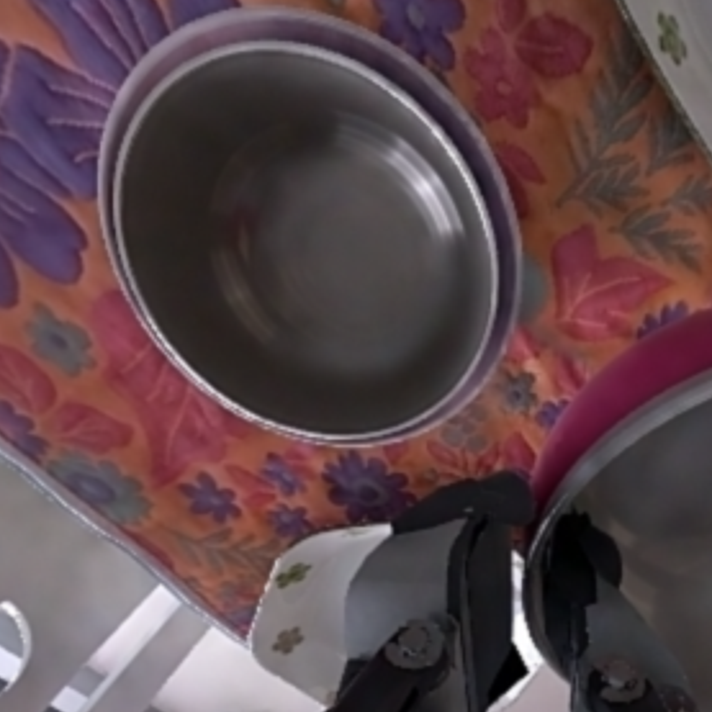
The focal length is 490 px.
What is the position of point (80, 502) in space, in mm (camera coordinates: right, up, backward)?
(-141, -93, -344)

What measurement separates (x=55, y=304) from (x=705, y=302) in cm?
31.5

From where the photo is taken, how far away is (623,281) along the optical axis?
23.5 centimetres

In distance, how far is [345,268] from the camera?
0.813ft

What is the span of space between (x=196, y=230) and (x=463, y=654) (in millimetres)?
197

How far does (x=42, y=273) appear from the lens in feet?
0.993

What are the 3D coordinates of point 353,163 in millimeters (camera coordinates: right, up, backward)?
(9, 71, -232)

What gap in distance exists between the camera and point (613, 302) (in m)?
0.239

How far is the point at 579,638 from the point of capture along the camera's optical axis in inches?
2.96

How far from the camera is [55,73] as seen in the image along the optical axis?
10.83 inches

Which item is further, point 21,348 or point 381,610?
point 21,348

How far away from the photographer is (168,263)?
0.227 meters

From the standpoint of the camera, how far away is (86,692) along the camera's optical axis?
150.5 centimetres

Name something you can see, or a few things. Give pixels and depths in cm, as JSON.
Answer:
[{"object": "bowl", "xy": [276, 255], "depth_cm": 25.1}]

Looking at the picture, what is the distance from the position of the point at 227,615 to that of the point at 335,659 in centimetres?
7.8

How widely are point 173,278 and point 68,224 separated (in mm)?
88
